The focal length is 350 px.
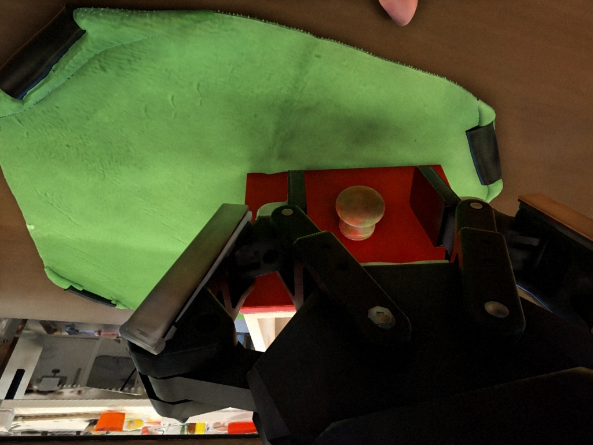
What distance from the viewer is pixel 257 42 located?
5.87 inches

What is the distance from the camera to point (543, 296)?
11.7 cm

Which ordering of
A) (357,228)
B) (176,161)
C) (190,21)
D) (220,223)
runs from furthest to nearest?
(176,161)
(357,228)
(190,21)
(220,223)

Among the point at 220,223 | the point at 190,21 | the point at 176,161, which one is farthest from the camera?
the point at 176,161

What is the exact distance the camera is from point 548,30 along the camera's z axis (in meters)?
0.15

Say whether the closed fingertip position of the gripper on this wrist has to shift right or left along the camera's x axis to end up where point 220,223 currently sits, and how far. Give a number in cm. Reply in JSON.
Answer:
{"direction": "left", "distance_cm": 5.4}

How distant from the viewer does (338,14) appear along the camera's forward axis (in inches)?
5.70

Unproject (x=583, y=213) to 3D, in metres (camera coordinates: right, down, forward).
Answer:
(0.213, -0.007, 0.260)

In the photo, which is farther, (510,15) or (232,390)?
(510,15)

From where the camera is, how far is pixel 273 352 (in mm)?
78

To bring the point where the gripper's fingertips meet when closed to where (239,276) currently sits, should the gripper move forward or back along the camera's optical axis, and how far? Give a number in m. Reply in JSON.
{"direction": "back", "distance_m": 0.048}

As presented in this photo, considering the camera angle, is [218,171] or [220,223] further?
[218,171]

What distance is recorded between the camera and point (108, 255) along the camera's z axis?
272mm

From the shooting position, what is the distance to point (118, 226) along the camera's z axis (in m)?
0.24

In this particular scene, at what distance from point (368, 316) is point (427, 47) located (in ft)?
0.44

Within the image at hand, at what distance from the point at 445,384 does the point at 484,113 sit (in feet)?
0.51

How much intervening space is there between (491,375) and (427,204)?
0.295 feet

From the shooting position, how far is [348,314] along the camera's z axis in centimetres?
7.9

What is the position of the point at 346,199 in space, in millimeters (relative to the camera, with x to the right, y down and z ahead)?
(24, -11, 165)

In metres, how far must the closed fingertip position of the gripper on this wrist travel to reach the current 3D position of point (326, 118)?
0.04

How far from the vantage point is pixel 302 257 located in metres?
0.10

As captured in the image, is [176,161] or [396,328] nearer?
[396,328]

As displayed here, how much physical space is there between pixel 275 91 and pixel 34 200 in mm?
171

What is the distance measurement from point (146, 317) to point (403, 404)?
0.06 m

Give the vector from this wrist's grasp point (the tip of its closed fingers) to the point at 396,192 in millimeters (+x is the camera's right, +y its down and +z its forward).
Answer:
(27, 3, 25)

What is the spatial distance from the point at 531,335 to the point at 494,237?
0.03m

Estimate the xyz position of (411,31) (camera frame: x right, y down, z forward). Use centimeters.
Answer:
(5.0, -8.3, 15.2)
